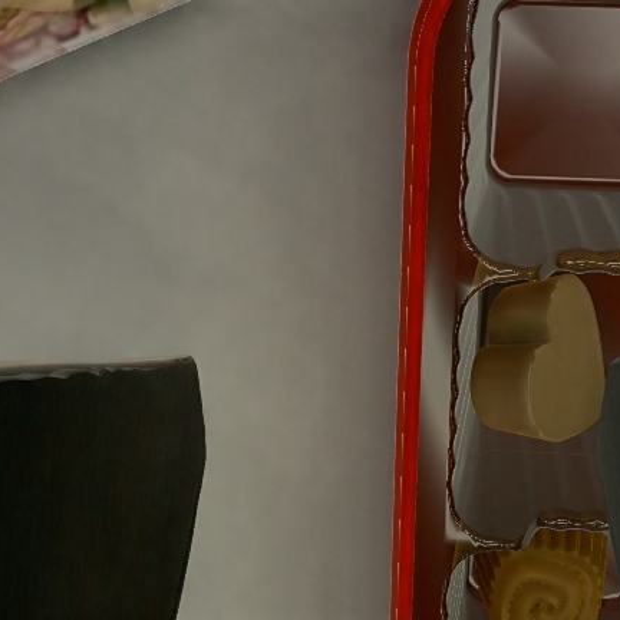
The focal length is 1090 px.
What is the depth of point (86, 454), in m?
0.066
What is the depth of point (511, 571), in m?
0.200
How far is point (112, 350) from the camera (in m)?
0.216
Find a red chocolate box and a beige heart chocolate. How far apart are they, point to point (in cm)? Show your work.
Red chocolate box: at (419, 49), depth ~ 13.9 cm
Beige heart chocolate: at (534, 376), depth ~ 18.1 cm
Offset in the image plane ~ 4.8 cm
Depth offset = 18.1 - 13.9 = 4.2 cm
Straight-line distance = sqrt(offset in the image plane**2 + depth offset**2) = sqrt(4.8**2 + 4.2**2) = 6.4 cm
